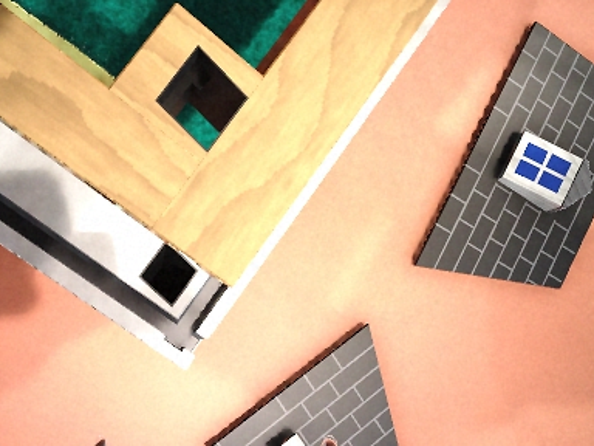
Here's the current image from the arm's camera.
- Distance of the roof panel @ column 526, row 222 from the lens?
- 30.7 cm
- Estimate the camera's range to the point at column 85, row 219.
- 17.8 cm
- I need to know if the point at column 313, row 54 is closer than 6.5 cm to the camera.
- no
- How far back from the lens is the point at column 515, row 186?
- 29.8 cm
